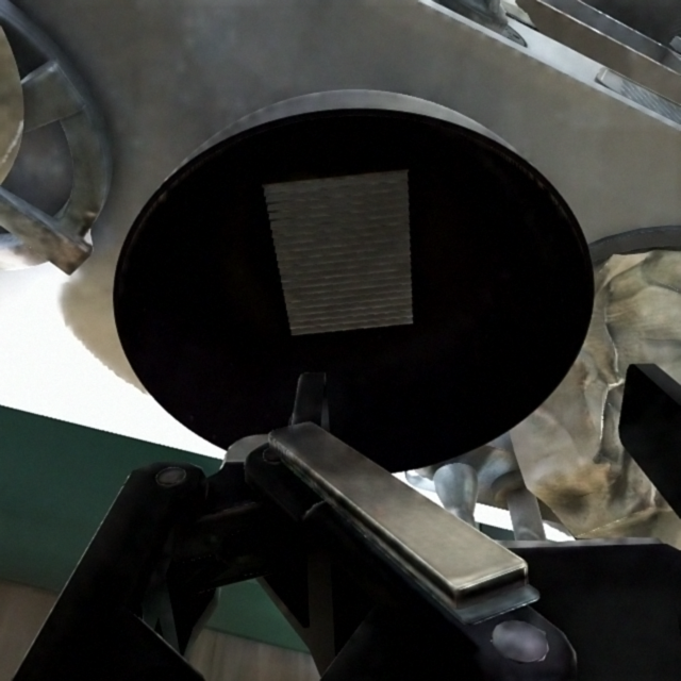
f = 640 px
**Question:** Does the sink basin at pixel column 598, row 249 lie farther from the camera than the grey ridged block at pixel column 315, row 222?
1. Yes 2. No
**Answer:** 1.

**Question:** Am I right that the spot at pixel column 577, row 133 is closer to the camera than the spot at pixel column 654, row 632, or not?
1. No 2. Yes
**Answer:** 1.

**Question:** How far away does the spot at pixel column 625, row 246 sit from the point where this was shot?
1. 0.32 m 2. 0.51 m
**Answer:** 1.

